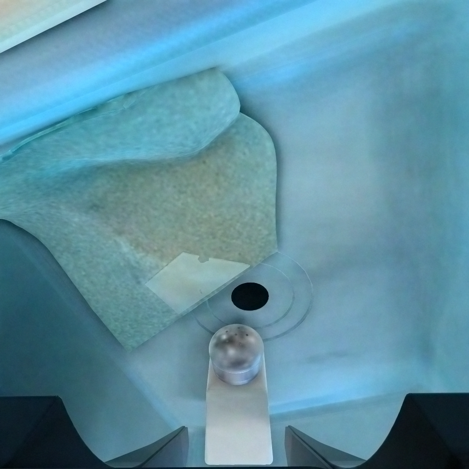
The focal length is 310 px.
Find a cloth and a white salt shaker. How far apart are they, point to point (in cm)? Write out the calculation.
Cloth: at (166, 233), depth ≈ 12.4 cm
White salt shaker: at (240, 363), depth ≈ 13.2 cm
Difference in the image plane ≈ 6.2 cm
Depth difference = 13.2 - 12.4 = 0.8 cm
Total distance = √(difference in the image plane² + depth difference²) = √(6.2² + 0.8²) = 6.3 cm
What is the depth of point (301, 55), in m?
0.086
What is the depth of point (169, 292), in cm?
13.9
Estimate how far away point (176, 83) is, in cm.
7.3
